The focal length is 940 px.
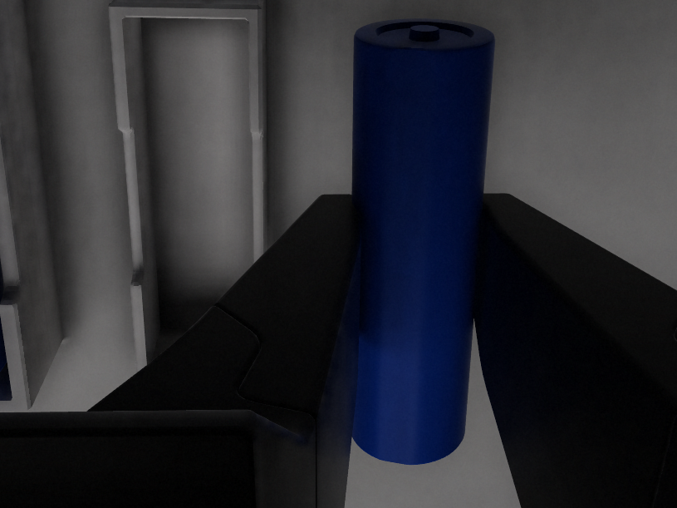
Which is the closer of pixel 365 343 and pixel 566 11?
pixel 365 343

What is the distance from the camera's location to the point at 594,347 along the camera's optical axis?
73 millimetres

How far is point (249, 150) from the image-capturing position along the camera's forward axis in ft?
0.443

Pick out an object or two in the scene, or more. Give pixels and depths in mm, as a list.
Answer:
- slim blue cylinder [439,201]: 97 mm

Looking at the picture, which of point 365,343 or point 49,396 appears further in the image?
point 49,396

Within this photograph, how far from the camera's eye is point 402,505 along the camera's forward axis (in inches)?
6.46

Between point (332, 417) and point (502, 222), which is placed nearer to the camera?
point (332, 417)

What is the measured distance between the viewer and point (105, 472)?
0.037 m

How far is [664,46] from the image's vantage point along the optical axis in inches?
5.13

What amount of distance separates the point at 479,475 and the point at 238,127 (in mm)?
74

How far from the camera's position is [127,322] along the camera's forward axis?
147mm

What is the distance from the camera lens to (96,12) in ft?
0.414

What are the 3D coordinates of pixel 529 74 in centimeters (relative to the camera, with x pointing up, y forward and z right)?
(2.5, 13.2, 2.7)

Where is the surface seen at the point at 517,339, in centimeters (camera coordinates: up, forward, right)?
(-0.8, 9.1, 1.7)

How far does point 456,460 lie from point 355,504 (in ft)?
0.064

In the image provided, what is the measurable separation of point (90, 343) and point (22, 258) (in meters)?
0.027

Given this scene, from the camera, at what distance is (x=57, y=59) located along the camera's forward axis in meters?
0.129

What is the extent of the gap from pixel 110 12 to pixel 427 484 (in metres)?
0.095
